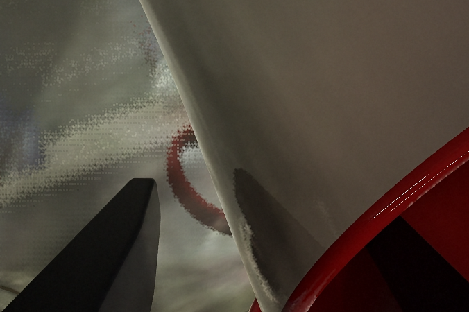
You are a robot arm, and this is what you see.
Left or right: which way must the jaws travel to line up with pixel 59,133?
Left

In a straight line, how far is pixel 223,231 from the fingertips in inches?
Roughly 8.2 inches

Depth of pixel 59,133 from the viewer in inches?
Roughly 7.8 inches

